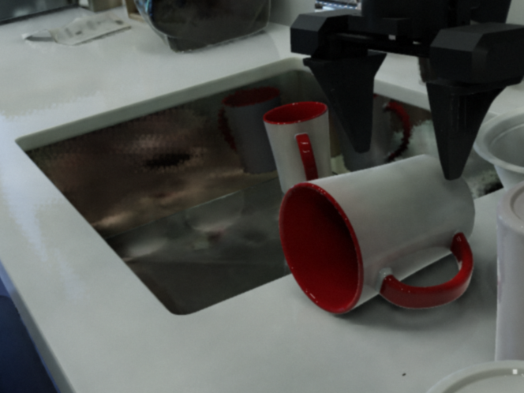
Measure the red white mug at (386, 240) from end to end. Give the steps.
Actual size ≈ 13.2 cm
Edge pixels: (287, 263), (474, 220)
Size in pixels = √((474 − 287)² + (263 − 220)²) = 192 px
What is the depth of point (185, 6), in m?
1.344
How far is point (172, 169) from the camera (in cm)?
119.2
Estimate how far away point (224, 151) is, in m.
1.222
